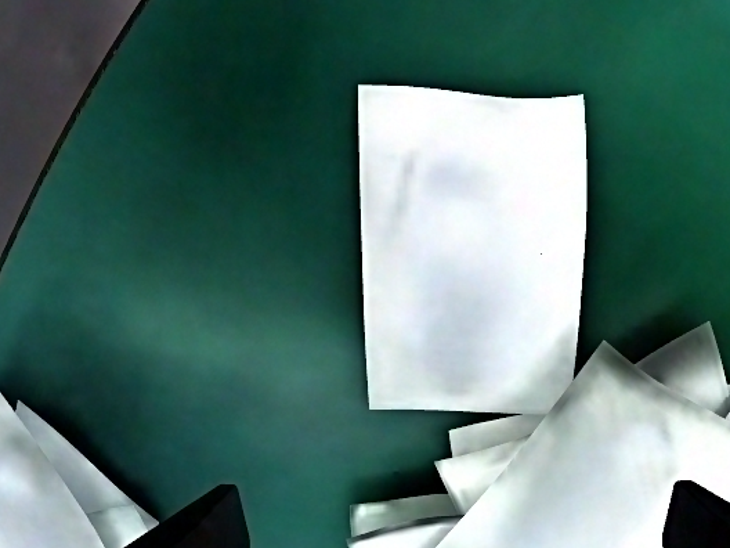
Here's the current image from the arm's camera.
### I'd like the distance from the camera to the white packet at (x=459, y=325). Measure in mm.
172 millimeters.

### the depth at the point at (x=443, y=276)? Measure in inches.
6.6 inches.

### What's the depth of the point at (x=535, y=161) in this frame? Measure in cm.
15.7 centimeters.

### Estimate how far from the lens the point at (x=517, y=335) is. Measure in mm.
172 millimeters.

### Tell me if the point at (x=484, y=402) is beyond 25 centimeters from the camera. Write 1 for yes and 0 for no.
0

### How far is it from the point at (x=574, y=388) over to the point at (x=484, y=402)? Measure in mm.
34 millimeters.

